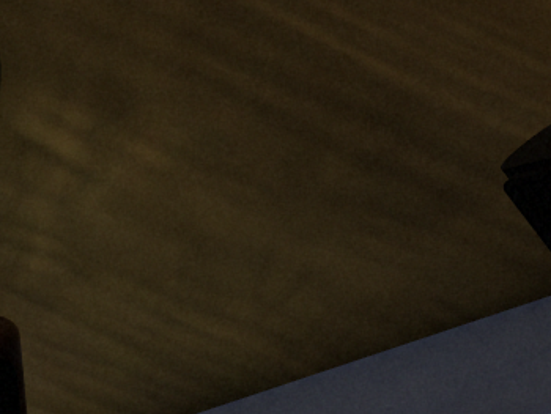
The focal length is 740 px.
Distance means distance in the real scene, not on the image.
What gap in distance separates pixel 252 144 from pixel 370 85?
40 mm

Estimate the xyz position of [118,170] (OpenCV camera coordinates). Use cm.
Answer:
(-5.0, -1.1, 23.7)

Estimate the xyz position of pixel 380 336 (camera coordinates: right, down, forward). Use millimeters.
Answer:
(37, 45, 257)

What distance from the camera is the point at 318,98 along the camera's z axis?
8.81 inches

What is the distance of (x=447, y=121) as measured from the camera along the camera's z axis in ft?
0.737

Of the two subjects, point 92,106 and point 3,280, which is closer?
point 92,106

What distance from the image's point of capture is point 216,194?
0.783 feet

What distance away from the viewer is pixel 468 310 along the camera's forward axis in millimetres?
251

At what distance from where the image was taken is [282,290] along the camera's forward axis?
25.2cm

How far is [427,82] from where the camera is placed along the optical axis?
0.722 ft

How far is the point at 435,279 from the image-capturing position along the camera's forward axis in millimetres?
247

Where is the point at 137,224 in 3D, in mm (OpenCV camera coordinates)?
(-46, 6, 245)

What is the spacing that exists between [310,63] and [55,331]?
133 millimetres

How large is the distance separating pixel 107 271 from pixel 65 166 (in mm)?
40

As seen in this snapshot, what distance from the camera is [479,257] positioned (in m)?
0.242

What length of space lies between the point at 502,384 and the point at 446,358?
25 mm

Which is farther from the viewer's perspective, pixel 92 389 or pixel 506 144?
pixel 92 389

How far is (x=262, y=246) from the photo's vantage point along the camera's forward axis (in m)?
0.246

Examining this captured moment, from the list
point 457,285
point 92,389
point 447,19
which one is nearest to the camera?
point 447,19

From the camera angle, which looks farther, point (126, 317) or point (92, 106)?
point (126, 317)

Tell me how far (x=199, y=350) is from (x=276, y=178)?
0.240 feet

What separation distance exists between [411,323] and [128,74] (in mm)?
125

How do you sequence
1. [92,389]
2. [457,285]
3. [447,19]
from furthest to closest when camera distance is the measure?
[92,389]
[457,285]
[447,19]
